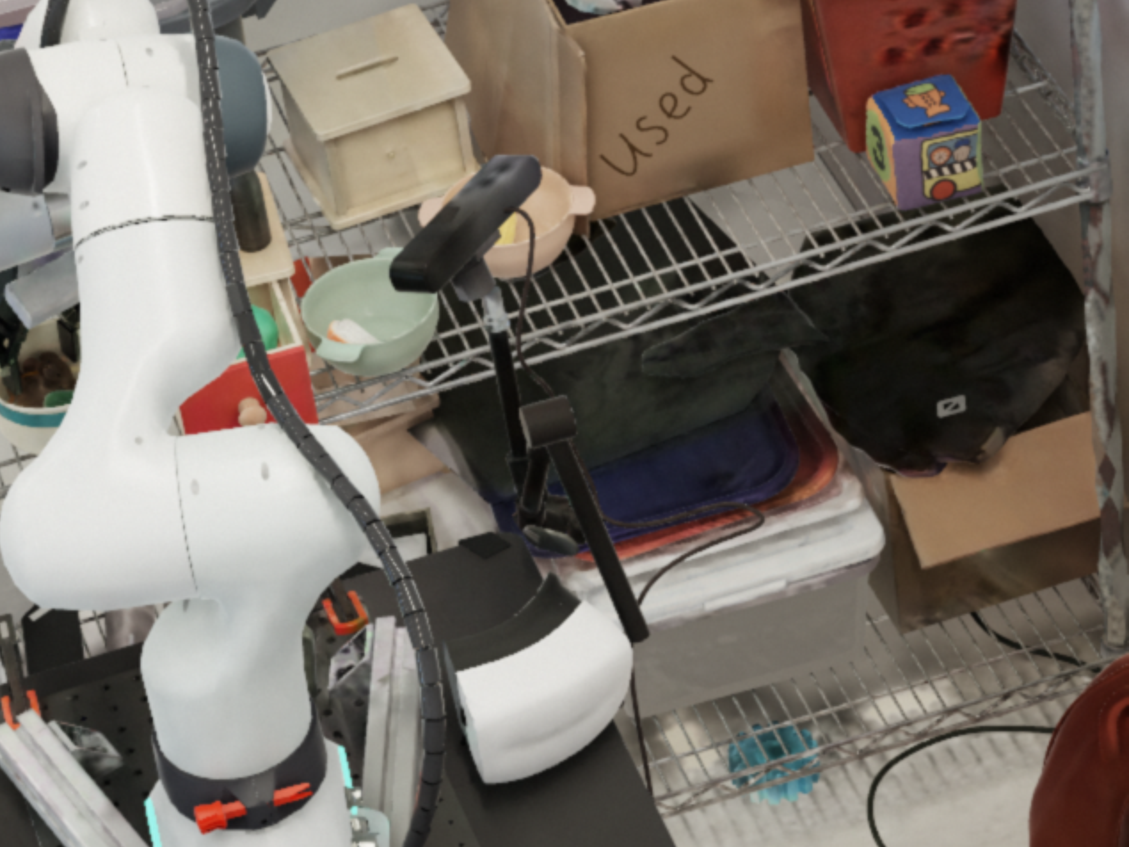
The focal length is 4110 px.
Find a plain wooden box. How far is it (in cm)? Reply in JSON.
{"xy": [395, 91], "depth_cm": 367.8}
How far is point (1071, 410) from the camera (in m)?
3.99
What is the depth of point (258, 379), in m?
2.75
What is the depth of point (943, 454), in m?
3.87
